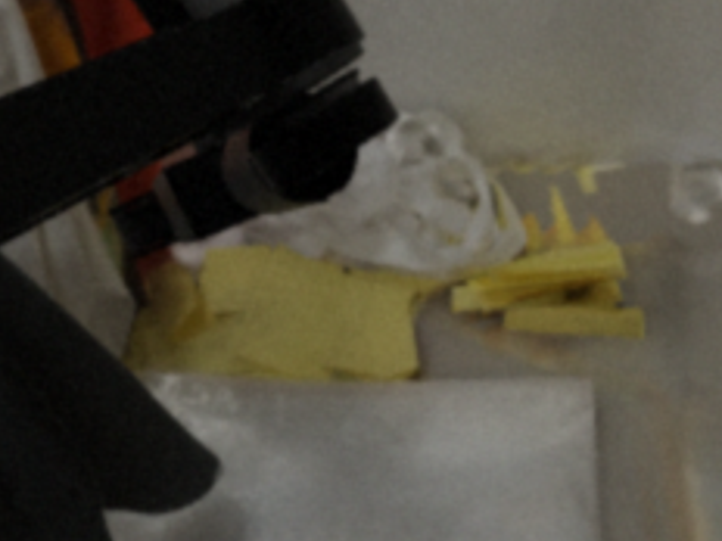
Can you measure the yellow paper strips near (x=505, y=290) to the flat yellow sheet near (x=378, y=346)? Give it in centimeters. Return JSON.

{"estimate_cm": 11.0}

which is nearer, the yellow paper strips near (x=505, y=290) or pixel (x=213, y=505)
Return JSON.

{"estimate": "pixel (x=213, y=505)"}

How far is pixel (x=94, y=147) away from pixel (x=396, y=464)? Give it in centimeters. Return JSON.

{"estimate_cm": 37.4}

